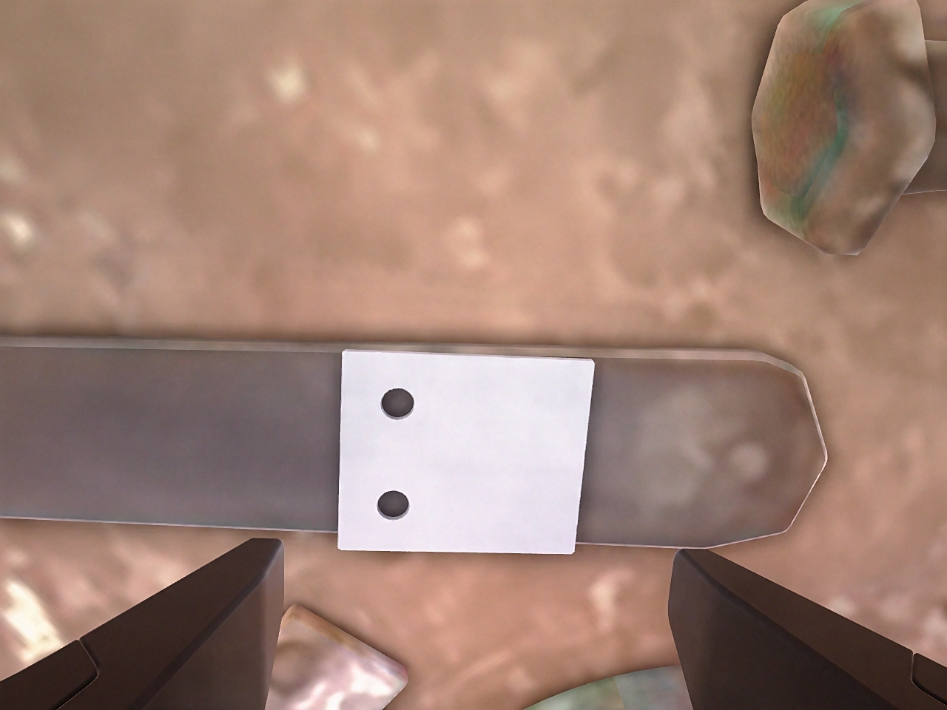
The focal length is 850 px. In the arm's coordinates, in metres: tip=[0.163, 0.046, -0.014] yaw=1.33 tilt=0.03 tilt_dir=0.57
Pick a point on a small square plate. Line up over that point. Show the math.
Small square plate: pixel (486, 453)
Spot straight below the gripper: (461, 470)
Error right in the picture ≈ 0.004 m
Error up in the picture ≈ 0.003 m
Picture right, in the arm's axes = (cos(yaw), sin(yaw)) = (cos(1.33), sin(1.33)) = (0.238, 0.971)
Picture up, in the arm's axes = (-sin(yaw), cos(yaw)) = (-0.971, 0.238)
Move = error right × picture right + error up × picture up = 0.004 × (0.238, 0.971) + 0.003 × (-0.971, 0.238) = (-0.002, 0.005) m
New position = tip + move = (0.163, 0.046) + (-0.002, 0.005) = (0.161, 0.051) m
Distance to move = √((-0.002)² + 0.005²) = 0.005 m
Lined up to begin with (within 0.02 m)? 0.005 < 0.02, so yes
